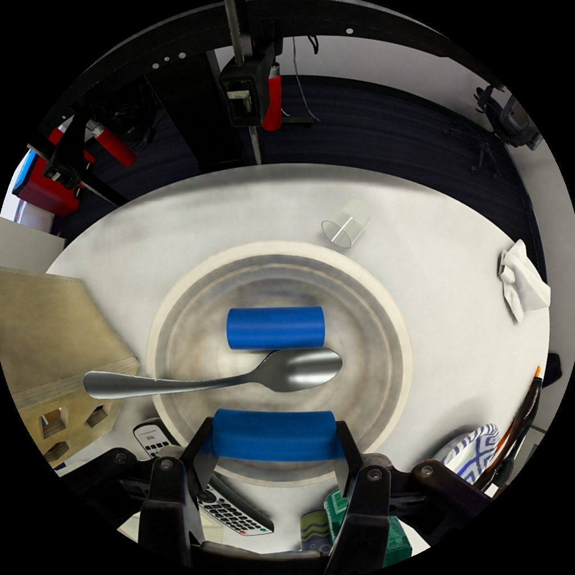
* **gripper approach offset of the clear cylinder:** 3.7 cm
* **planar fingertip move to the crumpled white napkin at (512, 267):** right: 29.2 cm, up: 10.5 cm
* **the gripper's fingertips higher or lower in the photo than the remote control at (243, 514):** higher
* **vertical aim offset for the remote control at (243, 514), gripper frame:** down: 16.5 cm
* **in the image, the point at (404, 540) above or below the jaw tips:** below
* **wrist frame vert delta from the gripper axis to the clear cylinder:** up: 12.9 cm
